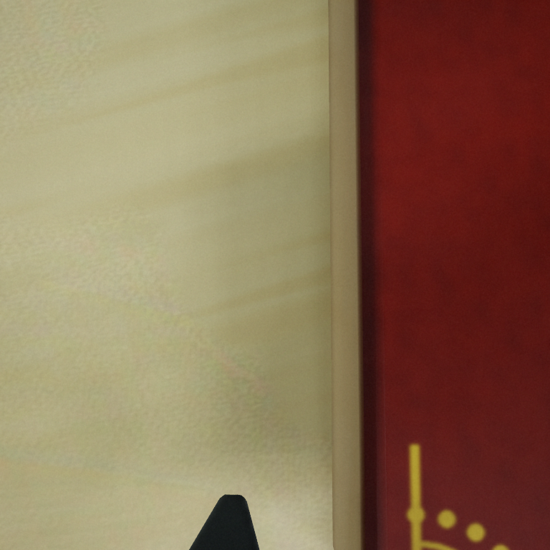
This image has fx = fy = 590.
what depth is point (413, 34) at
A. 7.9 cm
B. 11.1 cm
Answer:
B
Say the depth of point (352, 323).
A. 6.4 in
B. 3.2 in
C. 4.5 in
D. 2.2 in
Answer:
C
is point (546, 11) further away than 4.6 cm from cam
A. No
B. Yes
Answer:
B
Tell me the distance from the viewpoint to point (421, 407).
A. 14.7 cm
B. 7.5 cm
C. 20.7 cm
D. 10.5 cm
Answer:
D
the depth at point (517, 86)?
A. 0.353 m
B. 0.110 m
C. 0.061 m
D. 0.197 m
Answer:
B
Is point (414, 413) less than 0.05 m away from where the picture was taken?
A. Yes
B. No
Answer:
B
